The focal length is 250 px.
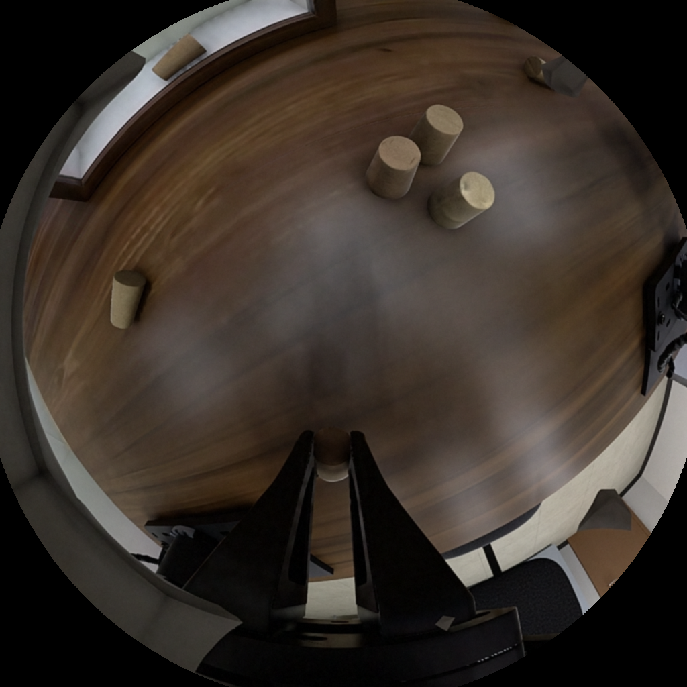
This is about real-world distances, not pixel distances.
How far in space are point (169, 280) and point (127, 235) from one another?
5.2 centimetres

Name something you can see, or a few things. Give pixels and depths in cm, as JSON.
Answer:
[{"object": "tan cork", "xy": [437, 124], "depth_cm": 6.5}, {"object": "pale cork", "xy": [471, 201], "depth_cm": 7.2}]

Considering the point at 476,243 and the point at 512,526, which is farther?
the point at 512,526

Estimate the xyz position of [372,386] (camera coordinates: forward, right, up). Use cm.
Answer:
(12.8, 1.5, -2.2)

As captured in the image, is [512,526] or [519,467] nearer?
[519,467]

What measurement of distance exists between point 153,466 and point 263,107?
0.275 meters

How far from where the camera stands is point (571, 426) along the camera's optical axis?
138 millimetres

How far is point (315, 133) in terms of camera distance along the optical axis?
0.093 m

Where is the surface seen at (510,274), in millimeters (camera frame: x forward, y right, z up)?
(110, 90, 37)

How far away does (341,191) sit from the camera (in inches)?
4.01

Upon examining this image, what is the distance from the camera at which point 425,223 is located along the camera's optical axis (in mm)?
105

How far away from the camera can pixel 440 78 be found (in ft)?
0.254

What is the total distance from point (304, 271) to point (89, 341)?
0.617ft

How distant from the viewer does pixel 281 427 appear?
136 millimetres

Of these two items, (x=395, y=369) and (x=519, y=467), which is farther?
(x=519, y=467)

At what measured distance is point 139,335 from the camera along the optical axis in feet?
0.403

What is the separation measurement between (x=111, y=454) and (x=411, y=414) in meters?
0.289

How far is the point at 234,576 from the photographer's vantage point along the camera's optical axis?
0.031 metres
